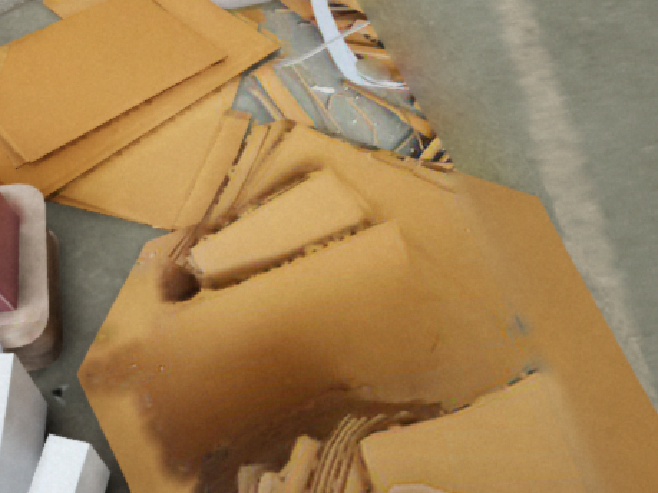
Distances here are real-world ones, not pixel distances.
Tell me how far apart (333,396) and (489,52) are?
1.384ft

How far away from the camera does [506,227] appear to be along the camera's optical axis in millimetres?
504

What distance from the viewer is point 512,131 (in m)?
0.607

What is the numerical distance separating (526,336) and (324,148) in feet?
0.690

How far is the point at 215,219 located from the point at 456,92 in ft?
0.947

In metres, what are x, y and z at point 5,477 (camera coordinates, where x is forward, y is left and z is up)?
(0.302, 0.164, -0.117)

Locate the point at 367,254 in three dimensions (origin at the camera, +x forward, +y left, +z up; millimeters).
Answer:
(457, -27, -5)

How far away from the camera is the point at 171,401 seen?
0.396 metres

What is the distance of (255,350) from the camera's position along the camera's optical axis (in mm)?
412

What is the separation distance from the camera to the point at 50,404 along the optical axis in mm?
416

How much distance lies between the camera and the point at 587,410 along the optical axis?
41.3cm

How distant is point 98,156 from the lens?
491 millimetres

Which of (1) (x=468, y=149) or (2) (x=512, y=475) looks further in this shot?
(1) (x=468, y=149)

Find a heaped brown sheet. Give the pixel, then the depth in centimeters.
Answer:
(106, 136), 50.0 centimeters

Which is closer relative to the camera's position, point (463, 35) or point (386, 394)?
point (386, 394)

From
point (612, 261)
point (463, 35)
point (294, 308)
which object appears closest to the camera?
point (294, 308)

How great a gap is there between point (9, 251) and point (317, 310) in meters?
0.208

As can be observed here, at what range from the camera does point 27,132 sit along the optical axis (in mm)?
480
